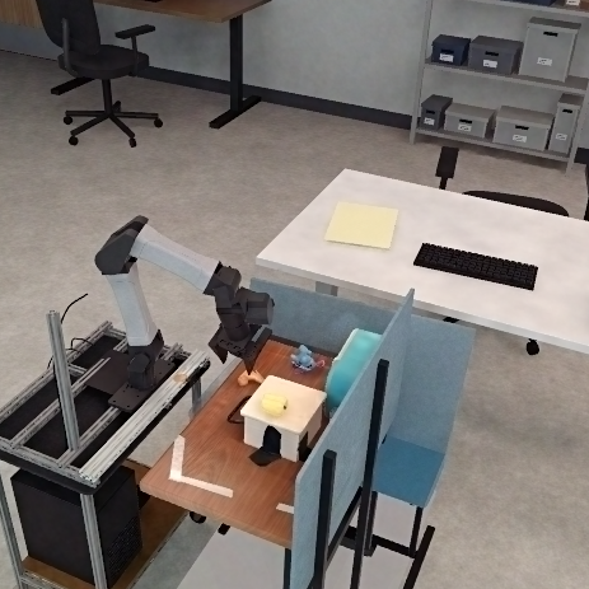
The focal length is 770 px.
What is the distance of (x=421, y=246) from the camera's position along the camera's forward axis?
242.4 cm

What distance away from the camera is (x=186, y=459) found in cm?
171.8

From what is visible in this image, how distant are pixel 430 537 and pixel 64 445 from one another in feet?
3.881

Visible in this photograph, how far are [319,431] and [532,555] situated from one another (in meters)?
0.973

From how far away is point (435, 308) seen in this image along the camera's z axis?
2.176 metres

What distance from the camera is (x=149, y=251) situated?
166.2cm

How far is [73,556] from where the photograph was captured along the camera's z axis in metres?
1.963

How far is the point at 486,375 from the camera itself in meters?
3.062

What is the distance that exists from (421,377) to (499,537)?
73.1 cm

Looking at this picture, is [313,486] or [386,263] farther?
[386,263]

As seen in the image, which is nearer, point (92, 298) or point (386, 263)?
point (386, 263)

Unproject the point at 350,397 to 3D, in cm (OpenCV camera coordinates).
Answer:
(10.9, 20.1, 150.2)

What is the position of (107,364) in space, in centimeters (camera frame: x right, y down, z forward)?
(-47.7, 17.8, 197.2)

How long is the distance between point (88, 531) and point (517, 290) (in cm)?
134.0

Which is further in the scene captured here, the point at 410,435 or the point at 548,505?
the point at 548,505

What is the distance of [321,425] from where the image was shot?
1.826 meters

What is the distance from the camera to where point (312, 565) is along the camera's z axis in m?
1.574
